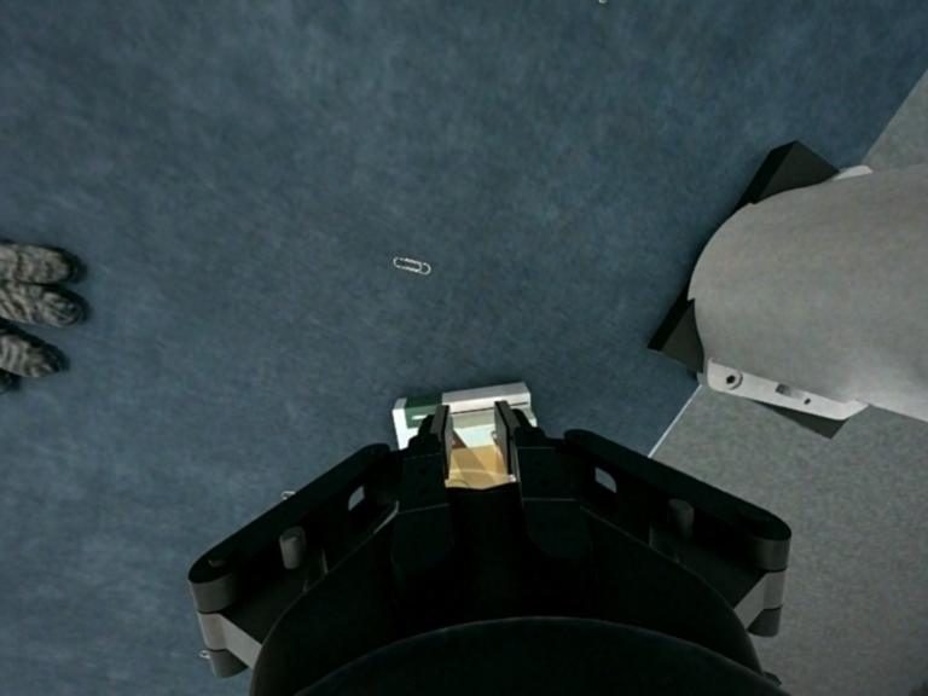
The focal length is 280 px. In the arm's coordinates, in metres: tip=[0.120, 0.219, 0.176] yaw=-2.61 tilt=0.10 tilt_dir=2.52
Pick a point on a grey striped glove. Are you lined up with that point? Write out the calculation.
Grey striped glove: at (40, 307)
Spot straight below the gripper: (463, 369)
Offset right in the image ≈ -0.295 m
Offset up in the image ≈ 0.078 m
Image right, in the arm's axes = (cos(yaw), sin(yaw)) = (cos(-2.61), sin(-2.61)) = (-0.862, -0.507)
Image up, in the arm's axes = (-sin(yaw), cos(yaw)) = (0.507, -0.862)
Move = offset right × image right + offset up × image up = -0.295 × (-0.862, -0.507) + 0.078 × (0.507, -0.862) = (0.294, 0.082) m
Goal = tip + move = (0.120, 0.219) + (0.294, 0.082) = (0.414, 0.301) m
Distance to move = √(0.294² + 0.082²) = 0.305 m
Lined up (within 0.02 m)? 0.305 ≥ 0.02, so no
